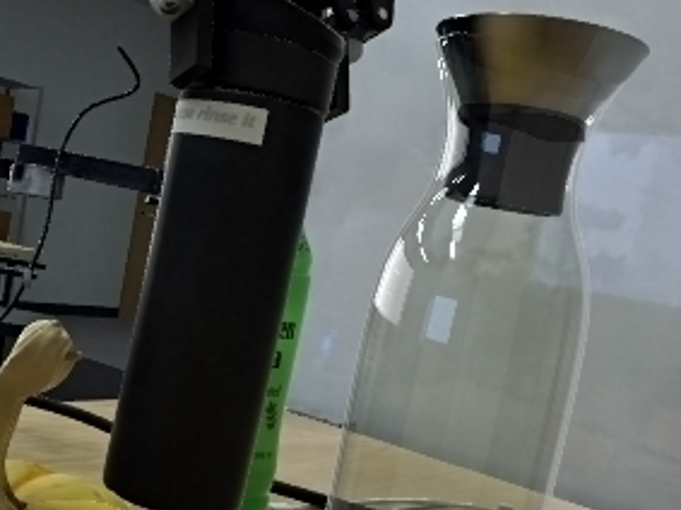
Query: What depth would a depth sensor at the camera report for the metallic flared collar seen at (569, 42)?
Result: about 14.3 inches
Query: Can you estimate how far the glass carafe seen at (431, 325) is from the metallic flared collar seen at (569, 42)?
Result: about 4.5 inches
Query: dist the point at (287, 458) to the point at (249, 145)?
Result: about 14.6 inches
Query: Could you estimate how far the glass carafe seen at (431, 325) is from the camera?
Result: about 14.4 inches
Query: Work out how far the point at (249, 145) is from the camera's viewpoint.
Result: about 14.7 inches
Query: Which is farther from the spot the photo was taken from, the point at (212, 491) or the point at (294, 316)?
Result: the point at (294, 316)
